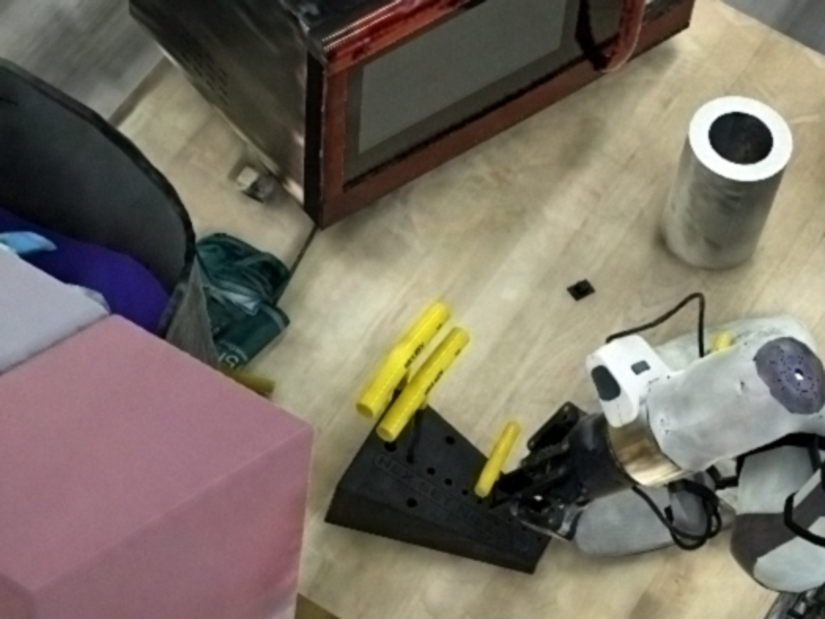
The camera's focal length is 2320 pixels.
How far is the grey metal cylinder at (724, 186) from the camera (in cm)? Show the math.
True size ≈ 18.1 cm
Opposite edges: (697, 268), (753, 99)
Apparent size = √((753 - 697)² + (268 - 99)²) = 178 px
Depth = focal length · true size / apparent size = 2320 · 18.1 / 178 = 235.9 cm
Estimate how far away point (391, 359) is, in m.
1.982
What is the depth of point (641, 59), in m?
2.448
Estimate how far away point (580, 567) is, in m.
2.150
